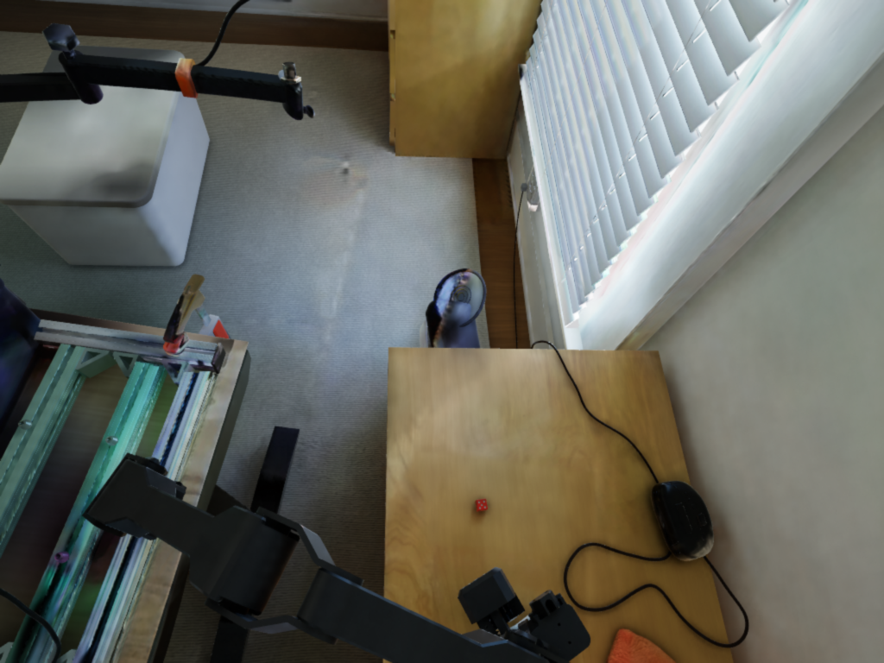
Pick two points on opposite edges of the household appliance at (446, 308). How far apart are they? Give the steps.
True size: about 15.0 cm
Opposite edges: (428, 306), (480, 312)
Size in the image = sqrt((480 - 428)^2 + (312 - 306)^2) = 52 px
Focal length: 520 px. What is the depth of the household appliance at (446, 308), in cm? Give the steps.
Distance from the camera = focal length * true size / size in the image = 520 * 15.0 / 52 = 150.0 cm
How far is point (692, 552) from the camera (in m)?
0.737
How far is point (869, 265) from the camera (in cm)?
54.4
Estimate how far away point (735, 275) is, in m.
0.756
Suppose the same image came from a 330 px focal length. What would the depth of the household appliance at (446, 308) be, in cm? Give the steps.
Distance from the camera = focal length * true size / size in the image = 330 * 15.0 / 52 = 95.2 cm
